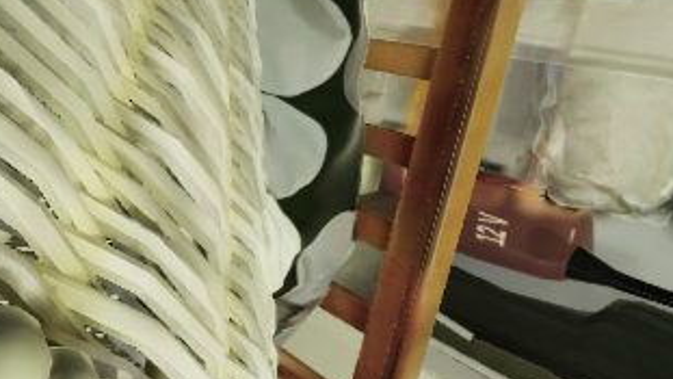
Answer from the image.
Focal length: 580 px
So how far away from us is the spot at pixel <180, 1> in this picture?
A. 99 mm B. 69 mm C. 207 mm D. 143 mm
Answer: A. 99 mm
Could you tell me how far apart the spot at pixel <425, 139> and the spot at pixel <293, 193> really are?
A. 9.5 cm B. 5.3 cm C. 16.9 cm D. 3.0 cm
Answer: C. 16.9 cm
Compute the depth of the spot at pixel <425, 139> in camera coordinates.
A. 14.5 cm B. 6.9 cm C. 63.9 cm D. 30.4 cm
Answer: C. 63.9 cm
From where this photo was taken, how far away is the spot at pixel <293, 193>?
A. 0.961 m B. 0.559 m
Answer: B. 0.559 m
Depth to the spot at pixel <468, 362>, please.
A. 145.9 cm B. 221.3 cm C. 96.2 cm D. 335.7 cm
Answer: A. 145.9 cm
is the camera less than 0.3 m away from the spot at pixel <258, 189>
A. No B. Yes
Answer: B. Yes
